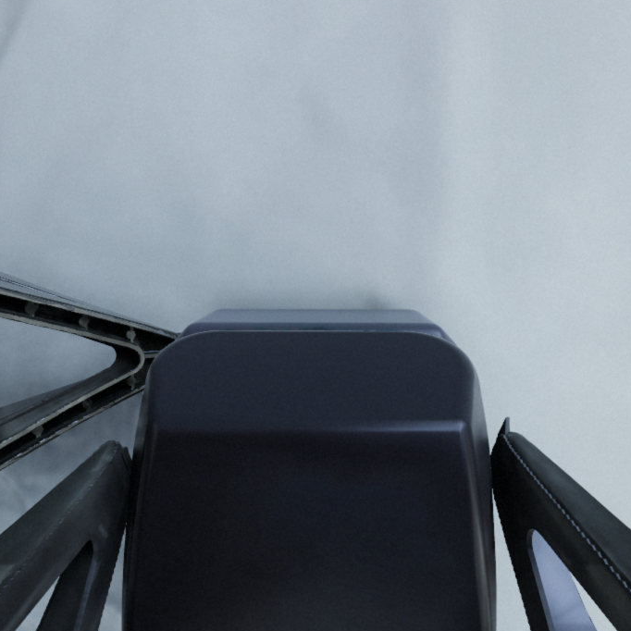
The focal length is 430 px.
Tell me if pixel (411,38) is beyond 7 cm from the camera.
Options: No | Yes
Yes
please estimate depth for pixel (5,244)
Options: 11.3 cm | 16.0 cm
16.0 cm
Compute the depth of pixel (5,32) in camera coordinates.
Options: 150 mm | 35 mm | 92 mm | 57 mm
150 mm
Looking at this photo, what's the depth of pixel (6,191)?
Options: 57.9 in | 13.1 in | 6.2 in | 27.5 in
6.2 in
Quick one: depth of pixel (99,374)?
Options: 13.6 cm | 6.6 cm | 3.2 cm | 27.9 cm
13.6 cm
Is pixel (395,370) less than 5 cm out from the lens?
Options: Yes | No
No
